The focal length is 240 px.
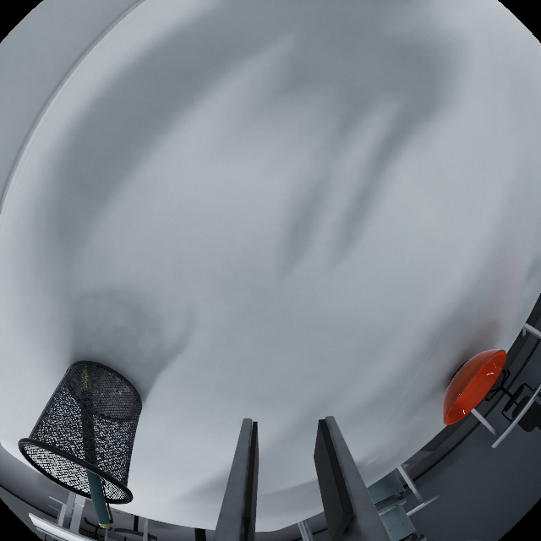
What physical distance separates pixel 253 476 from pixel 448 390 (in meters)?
0.358

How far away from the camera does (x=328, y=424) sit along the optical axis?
0.090 m

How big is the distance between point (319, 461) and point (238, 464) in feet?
0.136

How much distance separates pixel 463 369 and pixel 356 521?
1.133 feet

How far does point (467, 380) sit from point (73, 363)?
18.10 inches

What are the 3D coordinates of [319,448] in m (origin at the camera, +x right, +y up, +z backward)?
(0.022, -0.079, -0.086)

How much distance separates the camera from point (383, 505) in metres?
0.372

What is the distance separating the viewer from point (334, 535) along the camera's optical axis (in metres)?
0.046

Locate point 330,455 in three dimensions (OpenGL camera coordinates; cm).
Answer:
(2.2, -7.0, -7.1)

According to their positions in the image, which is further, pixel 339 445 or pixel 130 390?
pixel 130 390

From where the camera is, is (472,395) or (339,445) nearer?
(339,445)

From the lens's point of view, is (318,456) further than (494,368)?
No

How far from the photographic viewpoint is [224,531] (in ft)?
0.125

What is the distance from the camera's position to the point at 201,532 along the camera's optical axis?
18.65 inches

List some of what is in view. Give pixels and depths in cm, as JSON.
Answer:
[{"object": "black mesh pen cup", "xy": [133, 393], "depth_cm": 17.4}, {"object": "teal cylinder", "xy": [97, 483], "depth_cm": 10.4}, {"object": "orange bowl", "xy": [457, 402], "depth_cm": 29.6}]

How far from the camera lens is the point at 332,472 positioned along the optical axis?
0.063 metres

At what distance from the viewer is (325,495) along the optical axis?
6.5 centimetres

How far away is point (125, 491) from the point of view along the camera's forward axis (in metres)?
0.094
